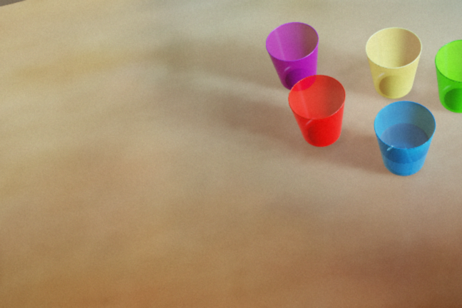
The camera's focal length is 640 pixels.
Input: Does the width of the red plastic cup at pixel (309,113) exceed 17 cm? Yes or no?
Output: no
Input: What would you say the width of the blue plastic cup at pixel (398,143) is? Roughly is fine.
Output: 8 cm
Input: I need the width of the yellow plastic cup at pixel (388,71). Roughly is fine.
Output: 7 cm
